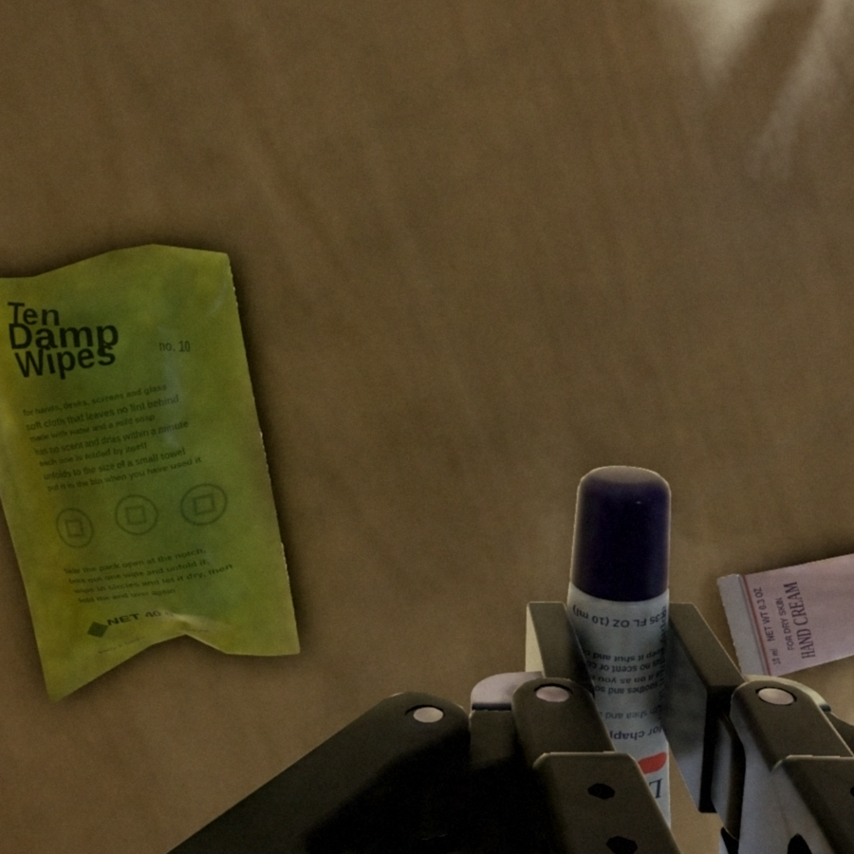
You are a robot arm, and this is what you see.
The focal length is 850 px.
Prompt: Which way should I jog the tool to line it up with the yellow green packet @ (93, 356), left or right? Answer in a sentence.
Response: For the yellow green packet, it's left.

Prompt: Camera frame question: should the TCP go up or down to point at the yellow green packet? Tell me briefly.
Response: Needs to go up.

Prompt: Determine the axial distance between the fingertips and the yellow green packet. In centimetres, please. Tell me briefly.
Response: 2.2 cm more.

